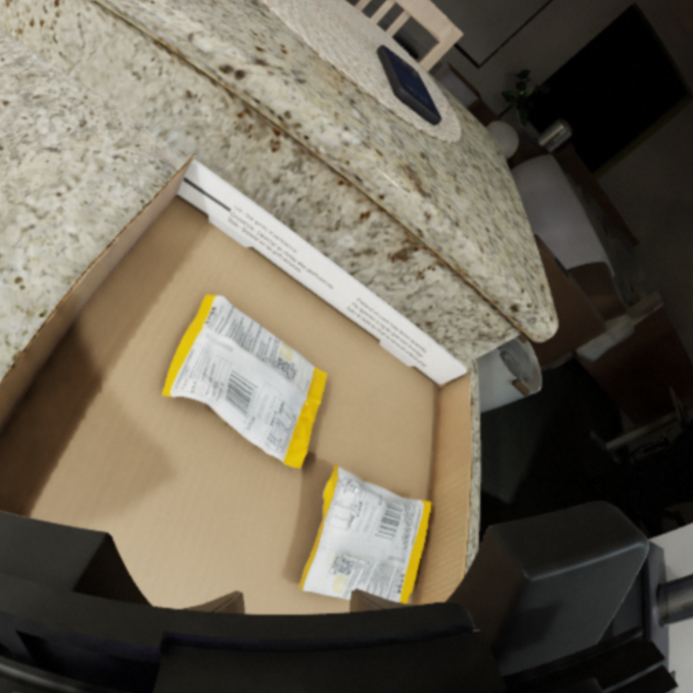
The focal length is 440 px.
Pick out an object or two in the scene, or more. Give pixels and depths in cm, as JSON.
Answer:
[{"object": "woven placemat", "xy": [330, 11], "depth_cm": 48.0}, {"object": "black phone", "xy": [405, 81], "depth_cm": 46.0}]

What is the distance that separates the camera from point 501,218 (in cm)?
48.8

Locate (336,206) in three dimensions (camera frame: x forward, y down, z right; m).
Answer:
(0.379, -0.123, -0.007)

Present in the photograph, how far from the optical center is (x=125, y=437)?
22.7 cm

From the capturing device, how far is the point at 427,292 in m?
0.444

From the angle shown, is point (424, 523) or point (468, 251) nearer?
point (424, 523)

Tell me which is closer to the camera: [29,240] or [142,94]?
[29,240]

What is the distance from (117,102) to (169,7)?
108 mm

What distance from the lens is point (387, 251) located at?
0.411m

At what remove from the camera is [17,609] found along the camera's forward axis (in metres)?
0.029

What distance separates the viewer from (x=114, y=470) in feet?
0.704

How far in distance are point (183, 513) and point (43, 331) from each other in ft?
0.414

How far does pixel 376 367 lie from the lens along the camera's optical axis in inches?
15.85

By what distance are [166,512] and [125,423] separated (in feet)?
0.184

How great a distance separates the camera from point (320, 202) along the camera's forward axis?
0.378 metres

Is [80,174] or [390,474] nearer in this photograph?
[80,174]

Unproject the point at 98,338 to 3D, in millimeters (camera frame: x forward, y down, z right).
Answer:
(237, -1, -148)

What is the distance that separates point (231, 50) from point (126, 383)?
0.251 m
